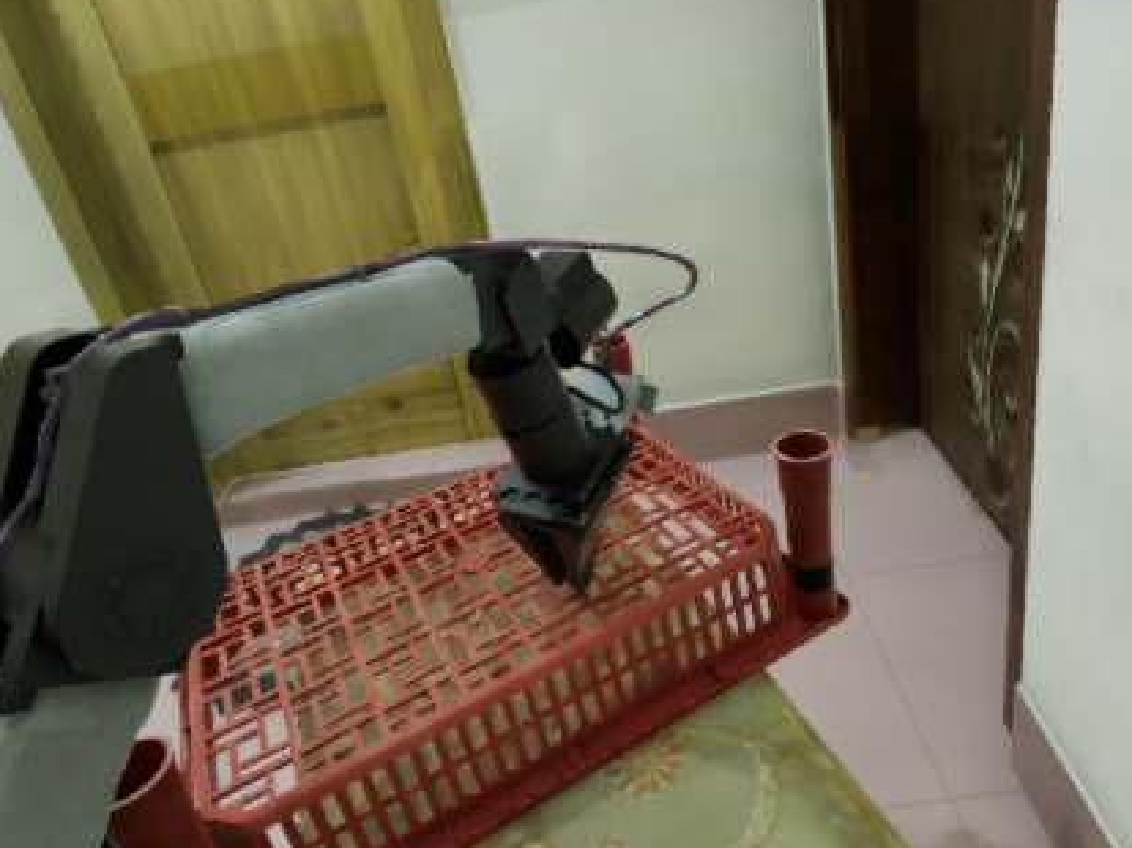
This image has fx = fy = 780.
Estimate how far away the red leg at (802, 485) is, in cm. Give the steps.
Real size ≈ 13.4 cm
Edges: (802, 429), (802, 590)
Size in the image = 590 - 429 = 161 px
Depth = focal length · real size / size in the image = 780 · 13.4 / 161 = 64.9 cm
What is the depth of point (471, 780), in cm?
56.0
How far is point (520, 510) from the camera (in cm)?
56.0
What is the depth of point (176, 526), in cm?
30.1
